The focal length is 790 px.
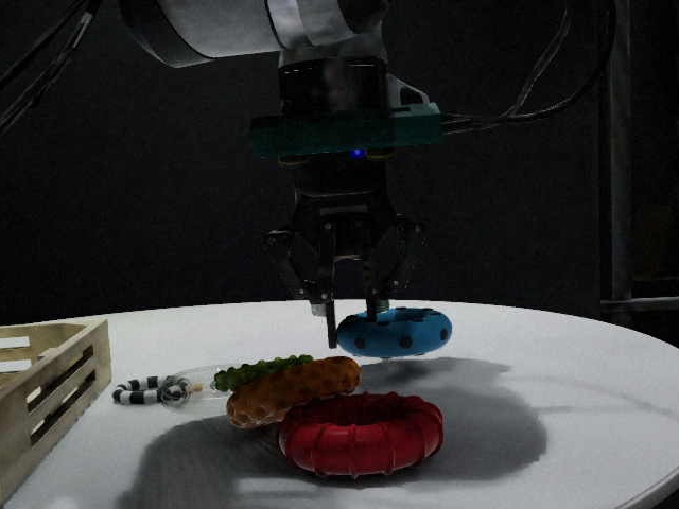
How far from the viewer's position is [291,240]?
2.122ft

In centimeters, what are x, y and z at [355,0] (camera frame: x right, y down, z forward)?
(1.1, -16.7, 52.1)

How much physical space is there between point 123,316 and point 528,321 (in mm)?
557

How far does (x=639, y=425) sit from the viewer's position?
47.8 cm

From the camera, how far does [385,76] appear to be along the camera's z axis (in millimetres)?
634

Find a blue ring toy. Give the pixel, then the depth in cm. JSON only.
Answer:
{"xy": [372, 337], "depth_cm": 62.0}

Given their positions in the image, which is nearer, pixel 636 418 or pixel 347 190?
pixel 636 418

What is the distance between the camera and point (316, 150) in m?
0.558

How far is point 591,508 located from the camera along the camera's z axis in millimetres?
362

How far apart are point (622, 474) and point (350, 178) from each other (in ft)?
1.008

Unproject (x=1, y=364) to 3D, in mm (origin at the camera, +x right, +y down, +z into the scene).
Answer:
(-339, 110, 805)

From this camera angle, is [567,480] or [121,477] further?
[121,477]

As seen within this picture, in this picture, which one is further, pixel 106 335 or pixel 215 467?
pixel 106 335

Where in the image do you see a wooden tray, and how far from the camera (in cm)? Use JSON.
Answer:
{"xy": [7, 425], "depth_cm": 43.0}

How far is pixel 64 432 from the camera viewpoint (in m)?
0.545

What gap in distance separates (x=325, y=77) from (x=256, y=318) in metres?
0.465

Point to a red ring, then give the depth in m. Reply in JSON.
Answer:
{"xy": [332, 443], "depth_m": 0.415}

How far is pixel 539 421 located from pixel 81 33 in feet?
1.197

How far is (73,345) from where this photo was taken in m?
0.578

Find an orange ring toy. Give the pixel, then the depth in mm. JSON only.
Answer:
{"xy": [323, 376], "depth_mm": 471}

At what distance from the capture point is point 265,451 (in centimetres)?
47.5
